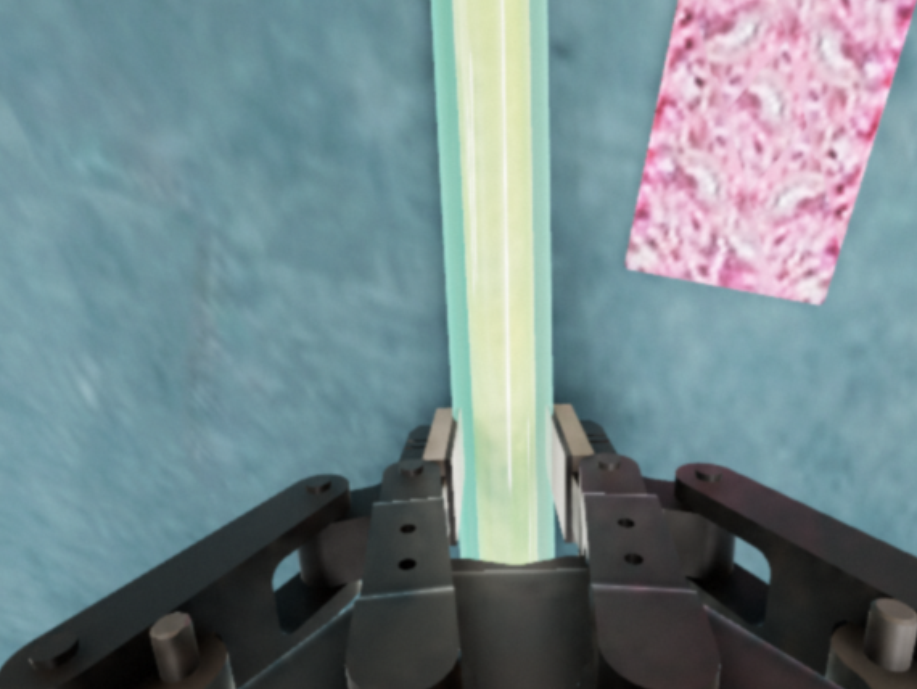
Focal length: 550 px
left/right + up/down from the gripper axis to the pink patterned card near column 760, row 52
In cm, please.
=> Right 6.2 centimeters, up 10.2 centimeters
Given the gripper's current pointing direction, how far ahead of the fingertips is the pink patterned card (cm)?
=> About 1.4 centimeters
